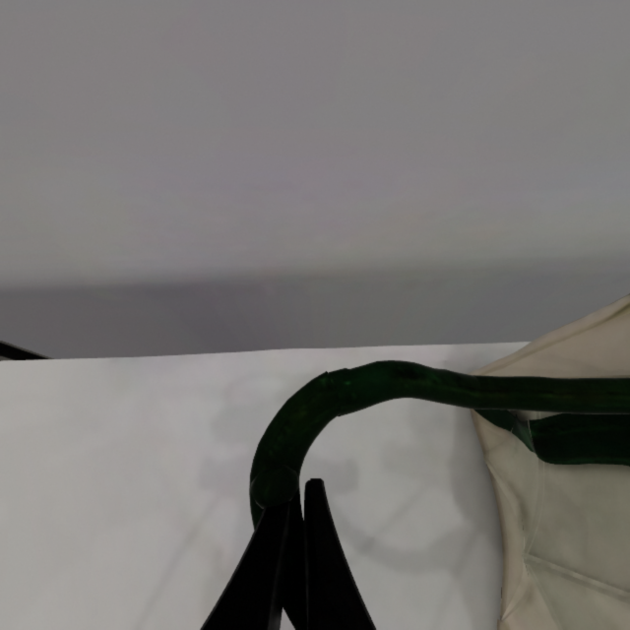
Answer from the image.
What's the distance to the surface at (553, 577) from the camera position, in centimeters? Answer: I'd estimate 17.7 cm.
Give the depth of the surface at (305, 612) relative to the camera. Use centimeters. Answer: About 9.0 cm from the camera.
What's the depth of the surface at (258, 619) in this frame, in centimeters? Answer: Its depth is about 6.5 cm.
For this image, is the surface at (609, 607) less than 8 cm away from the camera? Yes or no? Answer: no
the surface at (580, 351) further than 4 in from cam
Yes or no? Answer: yes
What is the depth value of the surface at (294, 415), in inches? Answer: 3.8 in from the camera.
